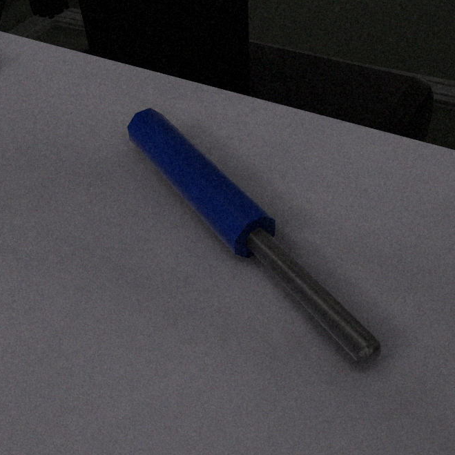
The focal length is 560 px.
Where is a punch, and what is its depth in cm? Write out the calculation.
Pixel: (258, 230)
Edge pixels: (237, 255), (273, 218)
Span in the image = √((273 - 237)² + (255 - 218)²) = 52 px
True span ≈ 1.5 cm
Depth = focal length × true span / span in the image = 560 × 1.5 / 52 = 16.2 cm
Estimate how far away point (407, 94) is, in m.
0.77
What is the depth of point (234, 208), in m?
0.16
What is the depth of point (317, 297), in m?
0.14
